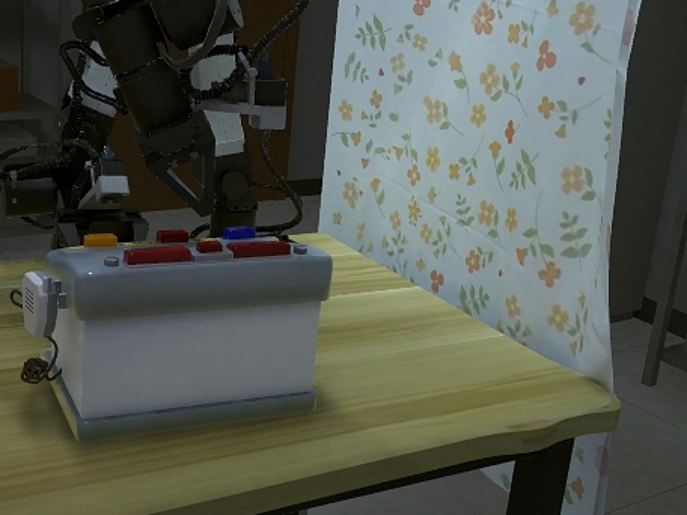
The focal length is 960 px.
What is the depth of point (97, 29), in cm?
84.3
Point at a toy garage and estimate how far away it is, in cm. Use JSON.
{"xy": [115, 323], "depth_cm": 80.0}
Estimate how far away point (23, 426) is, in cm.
83.4
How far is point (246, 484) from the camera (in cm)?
77.2
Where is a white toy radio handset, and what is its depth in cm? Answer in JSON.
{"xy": [42, 301], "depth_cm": 79.6}
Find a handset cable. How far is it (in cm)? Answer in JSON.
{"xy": [39, 369], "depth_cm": 86.5}
